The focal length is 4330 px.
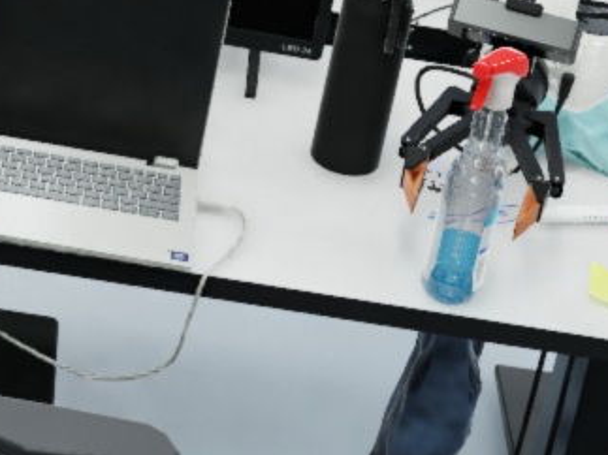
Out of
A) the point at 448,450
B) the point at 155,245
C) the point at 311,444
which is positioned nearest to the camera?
the point at 155,245

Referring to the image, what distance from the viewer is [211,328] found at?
5.963 meters

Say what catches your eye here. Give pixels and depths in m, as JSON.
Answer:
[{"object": "silver laptop", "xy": [57, 108], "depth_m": 4.573}, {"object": "spray bottle", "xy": [465, 228], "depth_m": 4.415}]

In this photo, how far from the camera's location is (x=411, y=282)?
4494mm

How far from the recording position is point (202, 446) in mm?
5674

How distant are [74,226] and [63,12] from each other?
0.819 feet

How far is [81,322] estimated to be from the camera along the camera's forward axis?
5.907 m

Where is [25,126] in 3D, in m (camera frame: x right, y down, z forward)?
(-0.295, -0.107, 4.581)

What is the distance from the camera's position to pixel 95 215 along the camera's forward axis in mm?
4458

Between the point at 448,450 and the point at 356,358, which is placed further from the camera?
the point at 356,358

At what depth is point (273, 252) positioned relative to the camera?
4494 millimetres

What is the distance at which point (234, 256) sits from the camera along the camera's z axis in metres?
4.470

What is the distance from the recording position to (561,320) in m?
4.484

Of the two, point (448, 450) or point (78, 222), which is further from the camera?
point (448, 450)

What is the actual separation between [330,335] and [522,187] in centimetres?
129.7

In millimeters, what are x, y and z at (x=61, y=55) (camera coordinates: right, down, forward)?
(-255, -181, 4552)

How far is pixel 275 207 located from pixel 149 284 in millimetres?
220

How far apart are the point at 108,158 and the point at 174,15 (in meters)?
0.170
